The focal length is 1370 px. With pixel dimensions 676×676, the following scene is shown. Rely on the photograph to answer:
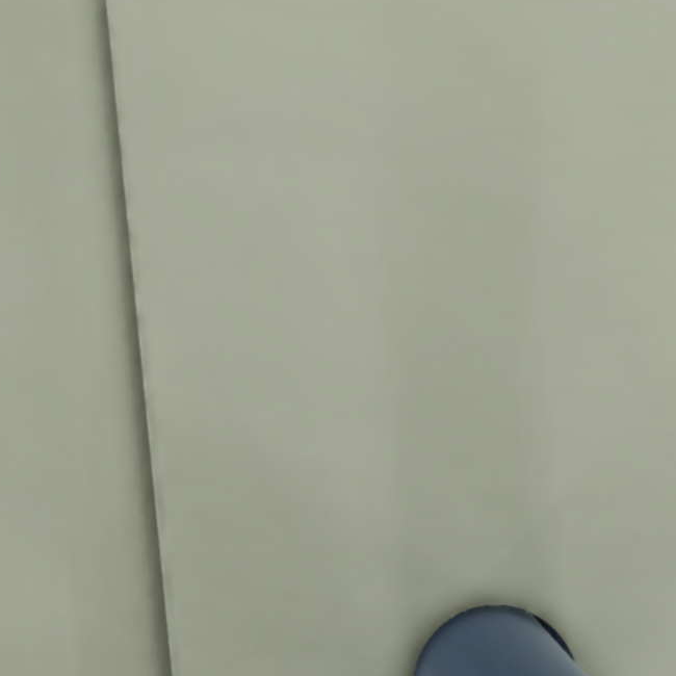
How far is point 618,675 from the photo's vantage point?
144mm

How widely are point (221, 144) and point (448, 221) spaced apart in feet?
0.083

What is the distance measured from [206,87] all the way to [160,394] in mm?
32

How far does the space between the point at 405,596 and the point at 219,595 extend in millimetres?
19

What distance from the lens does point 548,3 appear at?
5.66 inches

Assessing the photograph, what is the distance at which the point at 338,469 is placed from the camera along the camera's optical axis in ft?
0.468

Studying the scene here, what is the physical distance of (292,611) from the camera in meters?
0.143

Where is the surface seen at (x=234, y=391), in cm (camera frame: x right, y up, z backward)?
(-1.1, -0.5, -14.2)

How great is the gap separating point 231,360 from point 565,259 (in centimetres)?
3.6

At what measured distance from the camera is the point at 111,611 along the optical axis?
15.5 centimetres

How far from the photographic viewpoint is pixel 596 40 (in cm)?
14.4

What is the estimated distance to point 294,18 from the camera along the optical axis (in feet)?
0.469

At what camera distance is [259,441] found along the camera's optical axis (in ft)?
0.467

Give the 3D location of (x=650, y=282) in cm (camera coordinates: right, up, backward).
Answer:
(3.3, 0.6, -14.4)

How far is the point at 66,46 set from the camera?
6.12 inches

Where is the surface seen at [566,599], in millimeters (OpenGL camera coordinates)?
(23, -26, -144)

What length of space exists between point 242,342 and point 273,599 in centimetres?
2.6
